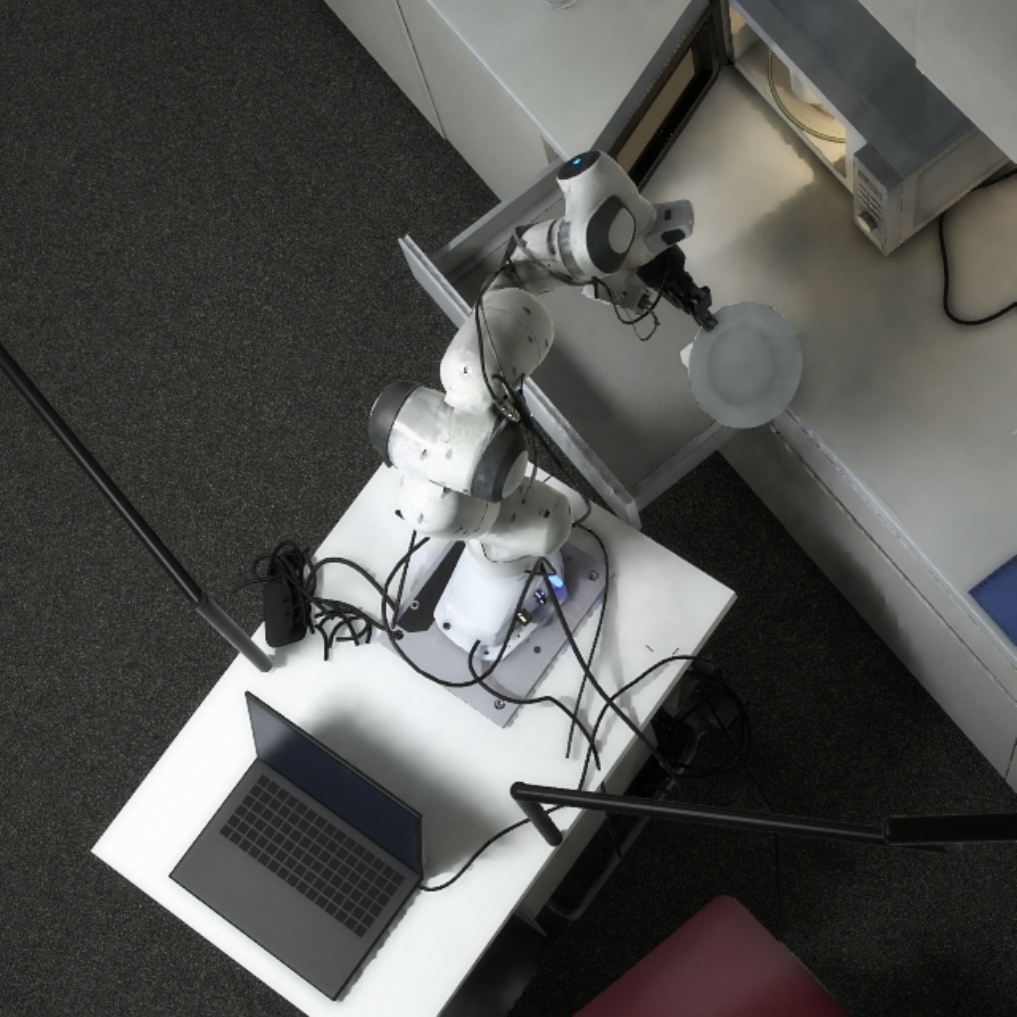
The breadth of the laptop at (275, 849) is about 1.1 feet.
The distance between the lens and the laptop at (275, 849) is 11.8 feet.
Of the pair the white plate at (757, 337) and the base cabinet door at (382, 32), the one farther out is the base cabinet door.
